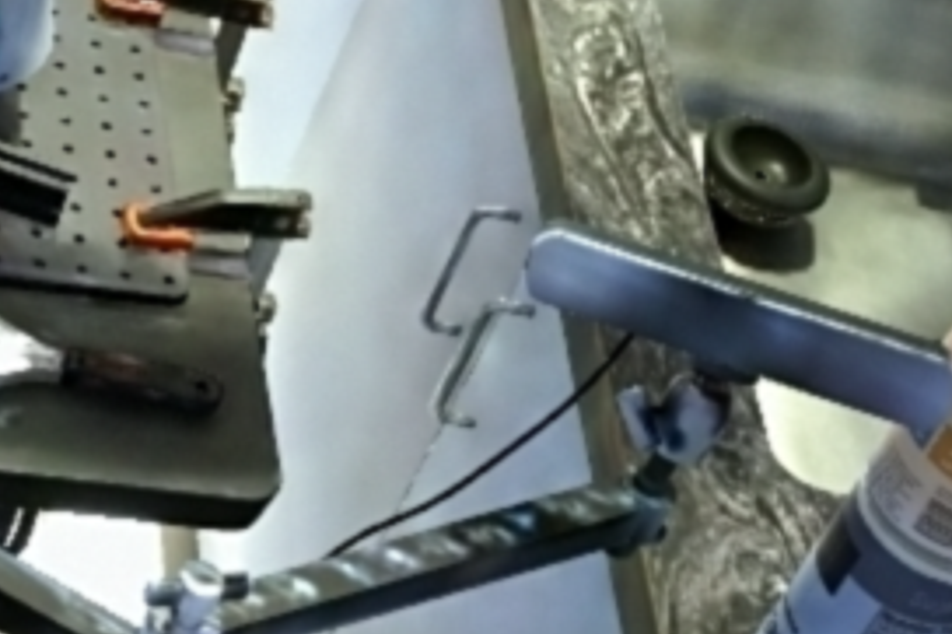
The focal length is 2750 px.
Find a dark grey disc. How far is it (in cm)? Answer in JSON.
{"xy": [761, 155], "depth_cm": 184.7}
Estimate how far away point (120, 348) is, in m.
1.523
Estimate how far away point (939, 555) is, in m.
1.153
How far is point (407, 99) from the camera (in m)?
1.958
